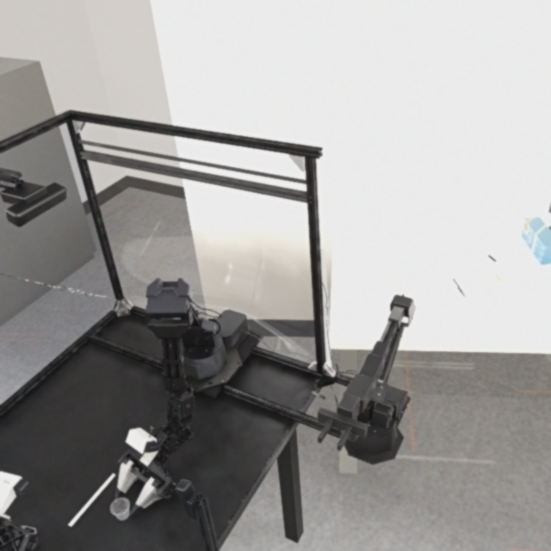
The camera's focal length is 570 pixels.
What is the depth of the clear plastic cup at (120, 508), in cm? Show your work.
True size ≈ 4.6 cm
Opposite edges: (120, 497), (120, 519)
Size in the image = 519 - 497 = 22 px
Depth = focal length × true size / size in the image = 570 × 4.6 / 22 = 119.2 cm
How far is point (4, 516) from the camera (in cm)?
115.3
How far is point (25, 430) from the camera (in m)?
1.51
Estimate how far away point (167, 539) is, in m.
1.23
